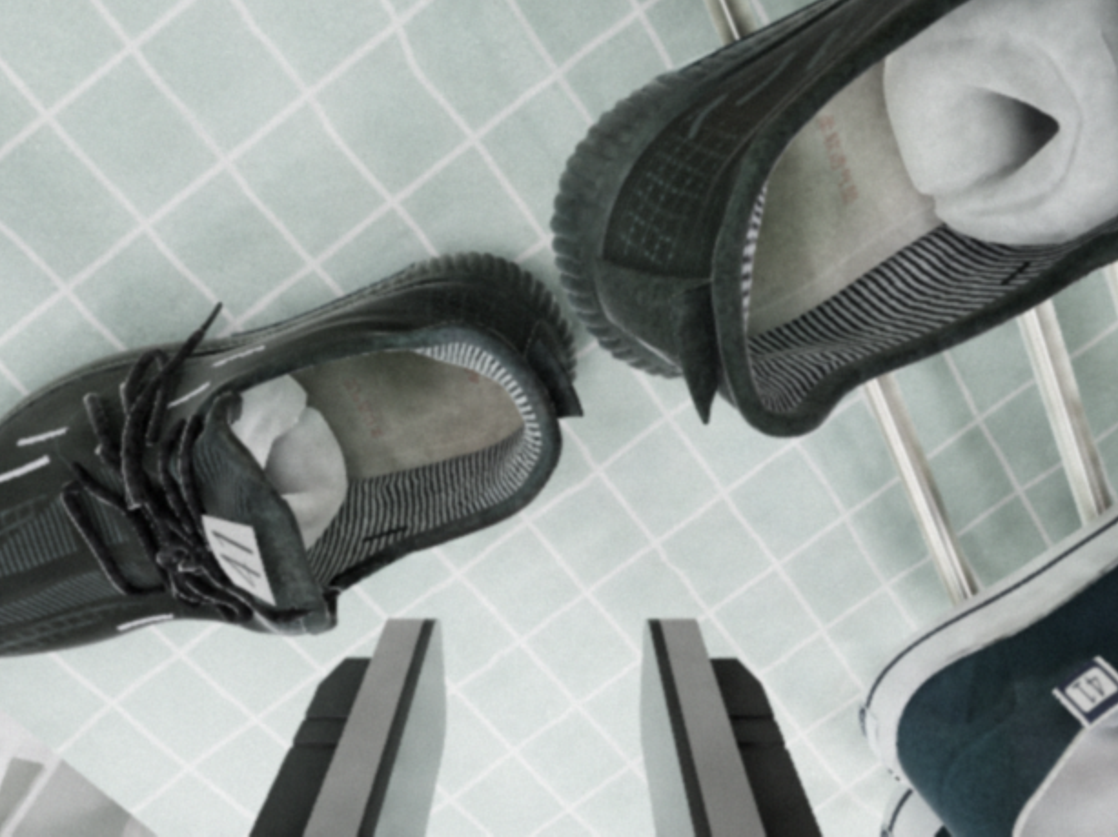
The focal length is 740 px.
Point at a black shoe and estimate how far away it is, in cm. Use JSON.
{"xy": [372, 437], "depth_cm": 28.2}
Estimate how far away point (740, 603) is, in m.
0.358
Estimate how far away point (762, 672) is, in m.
0.371
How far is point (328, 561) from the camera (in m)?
0.250
